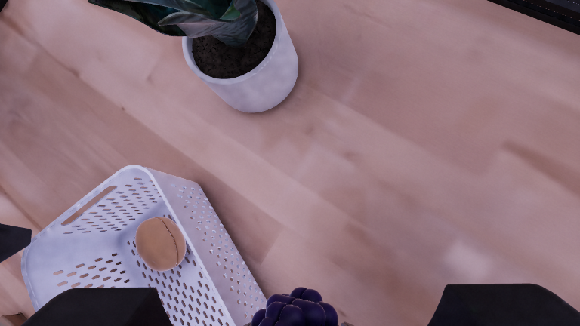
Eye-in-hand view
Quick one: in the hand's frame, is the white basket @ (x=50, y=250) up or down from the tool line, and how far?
Down by 11 mm
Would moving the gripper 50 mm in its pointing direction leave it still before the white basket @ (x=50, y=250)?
Yes
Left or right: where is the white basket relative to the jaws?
left
